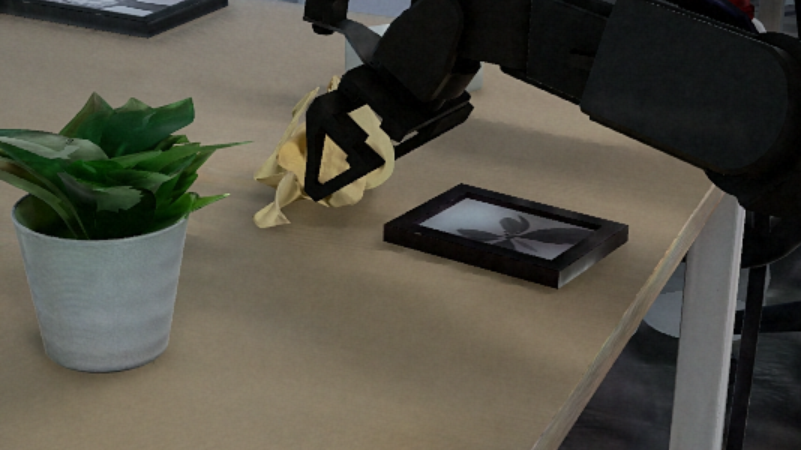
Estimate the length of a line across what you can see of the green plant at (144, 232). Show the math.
Physical size ≈ 15.1 cm
Edge pixels: (113, 109), (170, 329)
Size in pixels = √((170 - 113)² + (329 - 109)²) = 227 px
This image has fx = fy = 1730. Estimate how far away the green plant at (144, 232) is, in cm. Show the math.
Depth = focal length · physical size / size in pixels = 1730 · 15.1 / 227 = 115.1 cm
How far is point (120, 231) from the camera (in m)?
1.092
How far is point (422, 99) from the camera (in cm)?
126.0
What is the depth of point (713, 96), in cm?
102.3
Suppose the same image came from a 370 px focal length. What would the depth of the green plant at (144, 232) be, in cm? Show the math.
Depth = focal length · physical size / size in pixels = 370 · 15.1 / 227 = 24.6 cm
